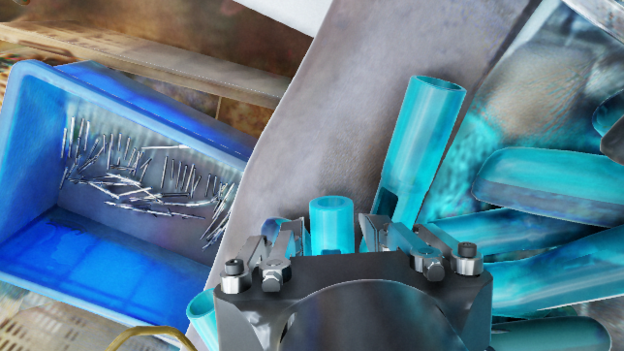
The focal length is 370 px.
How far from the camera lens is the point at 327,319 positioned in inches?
3.16

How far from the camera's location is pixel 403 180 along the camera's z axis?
20.3cm

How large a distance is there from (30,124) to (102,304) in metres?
0.258

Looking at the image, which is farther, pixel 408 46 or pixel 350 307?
pixel 408 46

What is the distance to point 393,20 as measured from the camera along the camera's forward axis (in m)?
0.199

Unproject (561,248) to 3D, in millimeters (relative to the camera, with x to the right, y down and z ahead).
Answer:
(138, 40, 198)

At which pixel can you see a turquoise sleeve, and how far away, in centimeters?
[327, 229], 21.9 centimeters

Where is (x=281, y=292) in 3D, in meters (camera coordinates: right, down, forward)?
(-0.010, 0.037, 0.116)

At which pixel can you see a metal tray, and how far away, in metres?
[616,22], 0.159 metres

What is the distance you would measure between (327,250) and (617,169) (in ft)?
0.551

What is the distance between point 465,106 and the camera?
0.699 feet

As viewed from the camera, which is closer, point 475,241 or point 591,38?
point 591,38

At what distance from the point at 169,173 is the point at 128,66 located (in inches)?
6.56

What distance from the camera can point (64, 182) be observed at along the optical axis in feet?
1.996

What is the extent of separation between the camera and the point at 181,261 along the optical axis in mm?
650

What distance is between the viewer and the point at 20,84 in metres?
0.422

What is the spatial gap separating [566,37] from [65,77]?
47.1cm

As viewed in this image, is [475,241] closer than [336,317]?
No

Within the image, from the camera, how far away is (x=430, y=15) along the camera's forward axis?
19.5 cm
